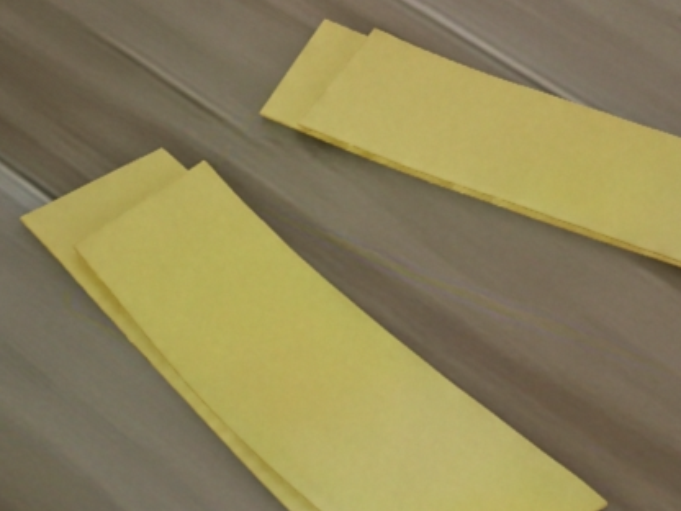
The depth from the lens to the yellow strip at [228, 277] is 54.3 cm.
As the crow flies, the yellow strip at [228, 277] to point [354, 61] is 9.6 cm.
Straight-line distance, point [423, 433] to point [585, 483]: 4.1 cm.
